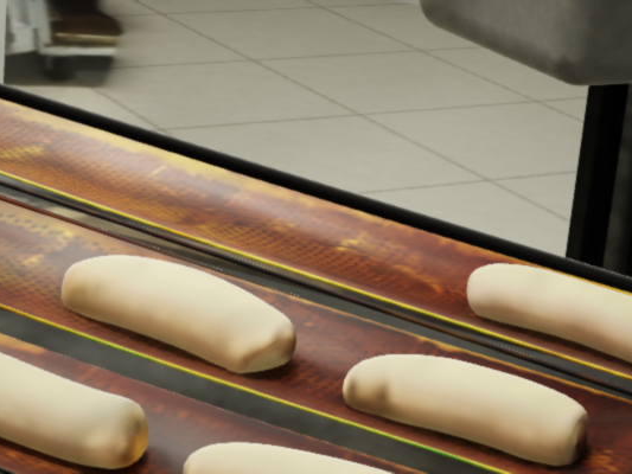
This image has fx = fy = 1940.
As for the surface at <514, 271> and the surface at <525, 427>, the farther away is the surface at <514, 271>.
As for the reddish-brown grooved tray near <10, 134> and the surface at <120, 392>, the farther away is the reddish-brown grooved tray near <10, 134>.
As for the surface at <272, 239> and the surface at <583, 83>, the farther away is the surface at <583, 83>.
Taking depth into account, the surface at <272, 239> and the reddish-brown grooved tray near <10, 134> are 16 cm apart.
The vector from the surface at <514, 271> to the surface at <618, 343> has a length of 5 cm.
